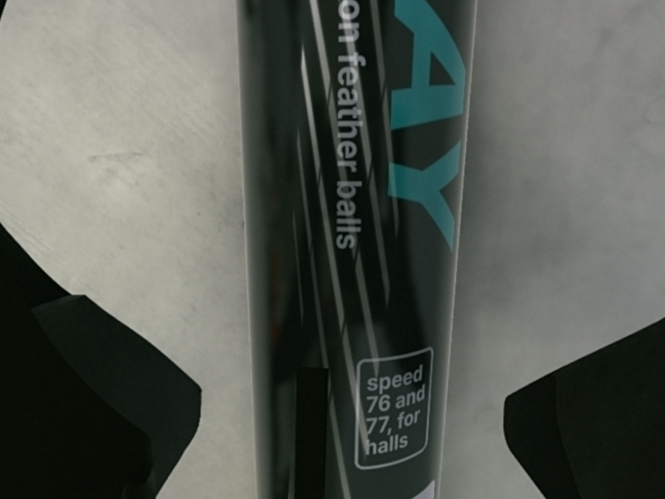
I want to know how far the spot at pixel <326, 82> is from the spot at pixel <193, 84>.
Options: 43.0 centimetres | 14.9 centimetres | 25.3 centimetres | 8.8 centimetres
8.8 centimetres
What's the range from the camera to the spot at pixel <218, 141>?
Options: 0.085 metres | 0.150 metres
0.150 metres
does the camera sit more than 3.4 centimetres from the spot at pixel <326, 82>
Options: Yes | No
Yes
